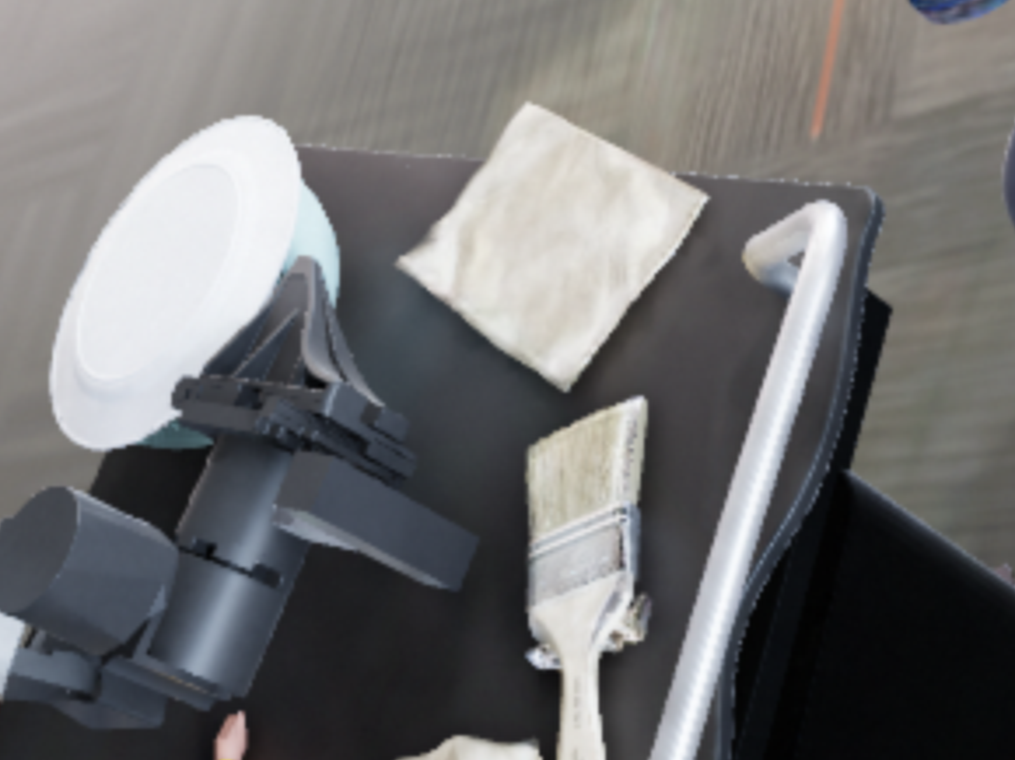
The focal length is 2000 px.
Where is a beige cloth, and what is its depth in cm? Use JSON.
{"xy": [519, 218], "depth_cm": 97.3}
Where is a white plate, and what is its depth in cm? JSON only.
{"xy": [225, 267], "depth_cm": 98.3}
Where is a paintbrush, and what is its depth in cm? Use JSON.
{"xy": [579, 530], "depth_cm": 82.7}
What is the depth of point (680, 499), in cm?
81.7
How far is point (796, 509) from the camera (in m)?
0.776
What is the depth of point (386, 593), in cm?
91.3
